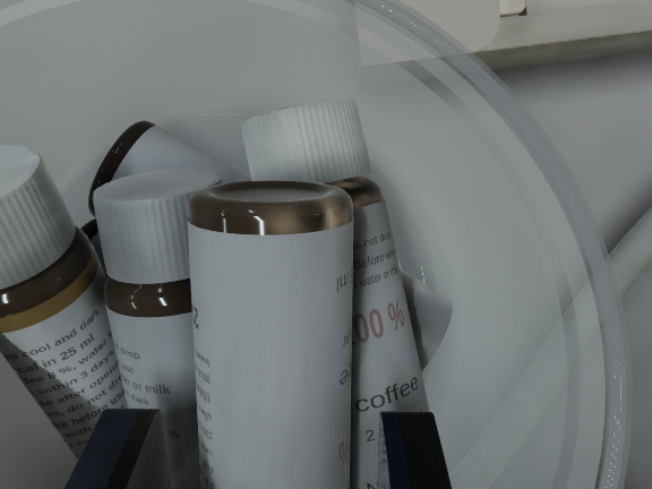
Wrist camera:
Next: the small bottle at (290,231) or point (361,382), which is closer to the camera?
small bottle at (290,231)
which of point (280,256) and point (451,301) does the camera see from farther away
point (451,301)
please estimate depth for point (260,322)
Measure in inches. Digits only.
3.3
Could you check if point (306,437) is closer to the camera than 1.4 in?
no
